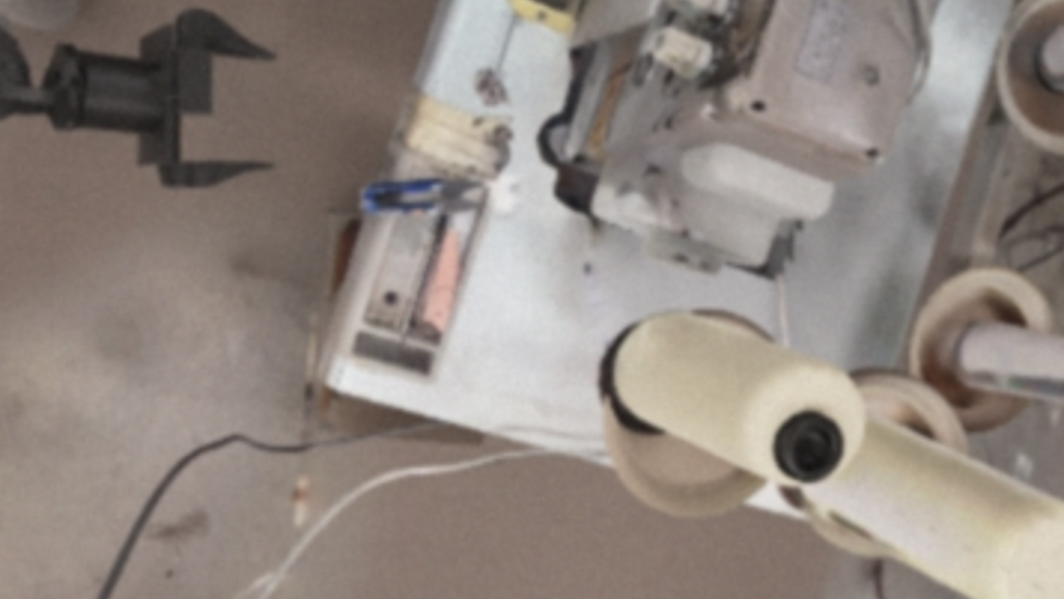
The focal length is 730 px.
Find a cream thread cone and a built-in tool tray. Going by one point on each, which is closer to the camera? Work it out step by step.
Cream thread cone: pixel (716, 379), depth ~ 33.5 cm
Built-in tool tray: pixel (388, 305), depth ~ 63.0 cm
Comparison: 33.5 < 63.0
Closer to the camera: cream thread cone
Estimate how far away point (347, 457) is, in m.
1.39
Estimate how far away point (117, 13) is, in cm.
125.9
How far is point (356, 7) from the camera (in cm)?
133.8
